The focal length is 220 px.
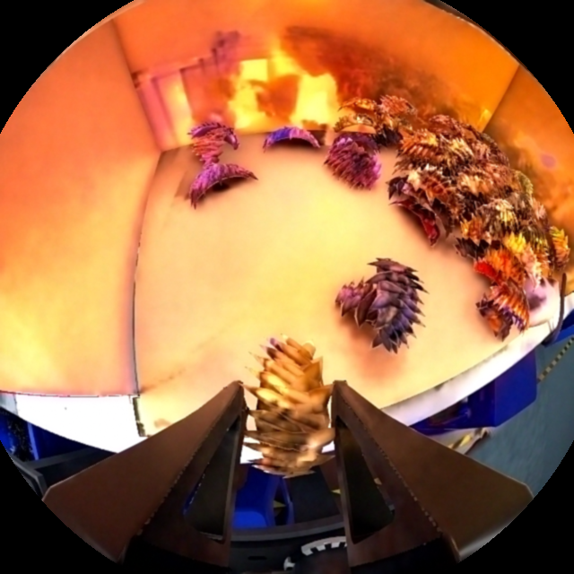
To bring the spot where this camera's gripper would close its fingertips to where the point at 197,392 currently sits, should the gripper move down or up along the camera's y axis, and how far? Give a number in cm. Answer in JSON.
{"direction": "down", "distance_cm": 3.3}

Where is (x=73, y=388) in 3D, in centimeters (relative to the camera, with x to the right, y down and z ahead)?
(-12.5, 6.0, 7.9)

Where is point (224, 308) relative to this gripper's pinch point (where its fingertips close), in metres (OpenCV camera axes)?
(-0.047, -0.027, 0.081)

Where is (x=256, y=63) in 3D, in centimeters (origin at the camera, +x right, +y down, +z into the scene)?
(-3.2, -23.9, 15.2)

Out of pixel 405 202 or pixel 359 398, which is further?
pixel 405 202

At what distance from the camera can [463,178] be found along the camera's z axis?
149 mm

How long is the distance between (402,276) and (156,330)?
0.591 ft

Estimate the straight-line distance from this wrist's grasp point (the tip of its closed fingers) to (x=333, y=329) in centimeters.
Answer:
8.5

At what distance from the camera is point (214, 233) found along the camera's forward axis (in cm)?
18.5

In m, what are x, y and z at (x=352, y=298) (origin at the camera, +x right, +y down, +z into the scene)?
(0.046, 0.008, 0.151)

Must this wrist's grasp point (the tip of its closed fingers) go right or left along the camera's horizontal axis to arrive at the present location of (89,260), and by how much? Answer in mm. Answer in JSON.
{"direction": "left", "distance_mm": 139}

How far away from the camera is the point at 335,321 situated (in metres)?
0.16

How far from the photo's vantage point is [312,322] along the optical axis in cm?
16.1

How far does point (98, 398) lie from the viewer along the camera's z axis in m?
0.14

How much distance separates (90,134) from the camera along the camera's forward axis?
0.10 metres

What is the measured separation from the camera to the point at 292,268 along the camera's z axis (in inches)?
6.90

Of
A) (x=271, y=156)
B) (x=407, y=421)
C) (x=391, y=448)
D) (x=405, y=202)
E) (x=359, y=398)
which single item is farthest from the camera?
(x=271, y=156)

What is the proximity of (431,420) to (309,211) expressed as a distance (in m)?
1.12

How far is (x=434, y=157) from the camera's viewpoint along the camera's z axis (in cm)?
14.9

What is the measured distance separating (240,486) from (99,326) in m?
0.98

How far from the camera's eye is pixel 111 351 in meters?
0.13

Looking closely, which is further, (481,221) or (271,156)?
(271,156)

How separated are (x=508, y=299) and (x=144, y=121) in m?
0.43

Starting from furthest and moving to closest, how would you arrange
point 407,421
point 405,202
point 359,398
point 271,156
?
point 271,156
point 405,202
point 407,421
point 359,398

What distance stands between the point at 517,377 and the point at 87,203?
39.70 inches

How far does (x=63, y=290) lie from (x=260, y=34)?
278 millimetres
